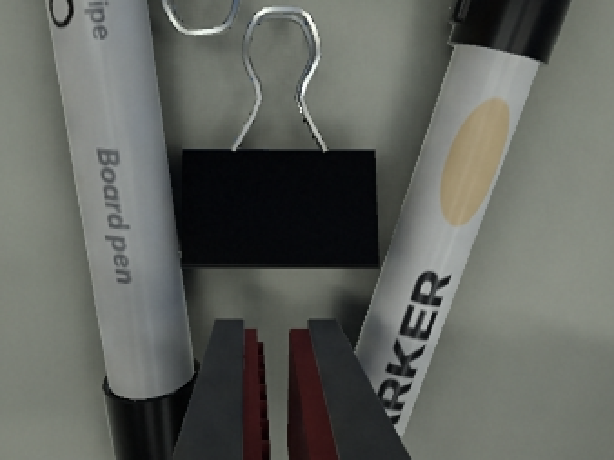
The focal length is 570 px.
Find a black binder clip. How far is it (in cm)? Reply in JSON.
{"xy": [287, 231], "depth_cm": 9.7}
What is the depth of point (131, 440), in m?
0.10
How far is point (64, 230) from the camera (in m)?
0.11
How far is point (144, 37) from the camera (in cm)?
9.0
